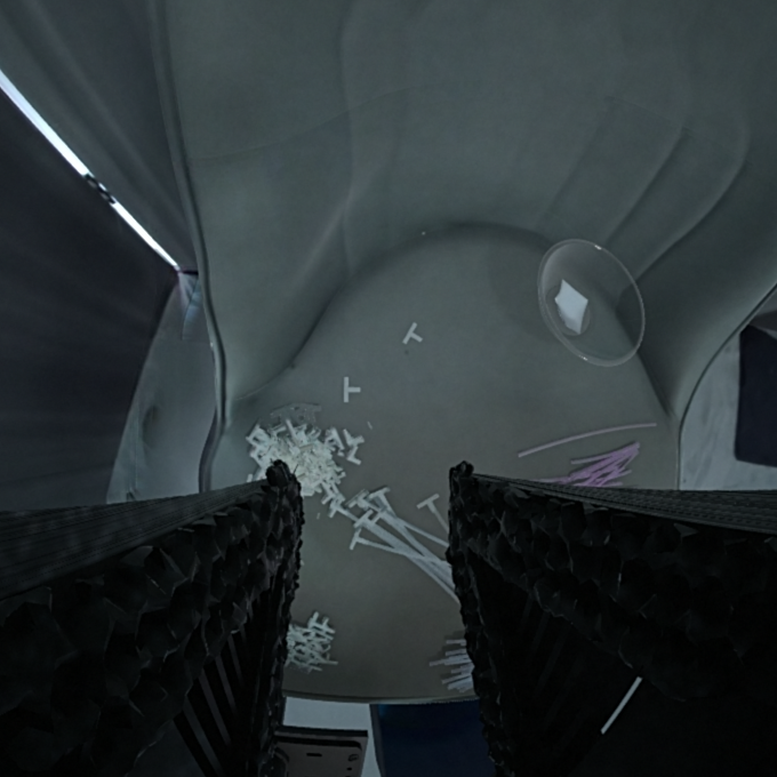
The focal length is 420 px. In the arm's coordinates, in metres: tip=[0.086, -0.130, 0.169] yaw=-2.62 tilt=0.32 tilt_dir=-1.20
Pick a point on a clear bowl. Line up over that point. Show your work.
Clear bowl: pixel (608, 337)
Where the gripper would land: (339, 439)
Error right in the picture ~ 0.234 m
Error up in the picture ~ 0.079 m
Picture right, in the arm's axes = (cos(yaw), sin(yaw)) = (cos(-2.62), sin(-2.62)) = (-0.867, -0.498)
Picture up, in the arm's axes = (-sin(yaw), cos(yaw)) = (0.498, -0.867)
Move = error right * picture right + error up * picture up = 0.234 * (-0.867, -0.498) + 0.079 * (0.498, -0.867) = (-0.164, -0.185) m
Goal = tip + move = (0.086, -0.130) + (-0.164, -0.185) = (-0.078, -0.315) m
Distance to move = sqrt((-0.164)**2 + (-0.185)**2) = 0.247 m
Lined up to begin with (within 0.02 m)? 0.247 >= 0.02, so no
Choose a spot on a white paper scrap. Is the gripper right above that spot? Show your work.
White paper scrap: pixel (570, 315)
Where the gripper would land: (339, 439)
Error right in the picture ~ 0.204 m
Error up in the picture ~ 0.101 m
Picture right, in the arm's axes = (cos(yaw), sin(yaw)) = (cos(-2.62), sin(-2.62)) = (-0.867, -0.498)
Picture up, in the arm's axes = (-sin(yaw), cos(yaw)) = (0.498, -0.867)
Move = error right * picture right + error up * picture up = 0.204 * (-0.867, -0.498) + 0.101 * (0.498, -0.867) = (-0.127, -0.189) m
Goal = tip + move = (0.086, -0.130) + (-0.127, -0.189) = (-0.041, -0.319) m
Distance to move = sqrt((-0.127)**2 + (-0.189)**2) = 0.228 m
Lined up (within 0.02 m)? 0.228 >= 0.02, so no
